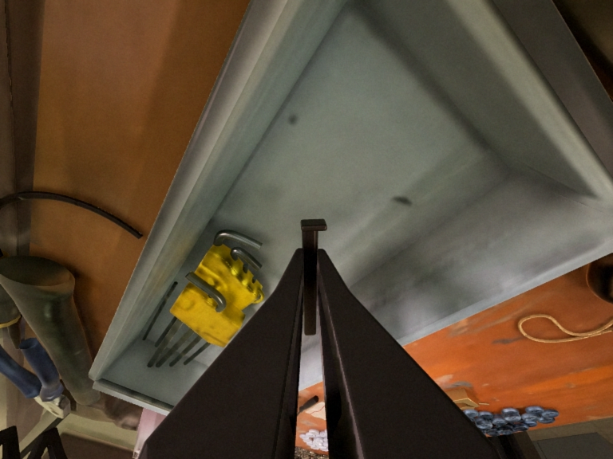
The tan rubber band near (599, 329) vs the blue handled pliers near (33, 383): is the first one farther from the camera? (yes/no)
no
I'd like the distance from the camera to the spot at pixel (527, 458).
0.434 meters
Determine whether the spot at pixel (268, 224) or the spot at pixel (540, 201) is closer to the camera.
the spot at pixel (540, 201)
Tell me which of the spot at pixel (403, 1) and the spot at pixel (291, 166) is more distant from the lens.
the spot at pixel (291, 166)
please estimate depth for the spot at pixel (29, 382)
0.255 meters
Distance of the spot at pixel (298, 287) from camera < 0.048 meters? (yes/no)
no
How distant is the blue handled pliers near (33, 383) from the tan rubber band near (599, 329)?
0.534 meters
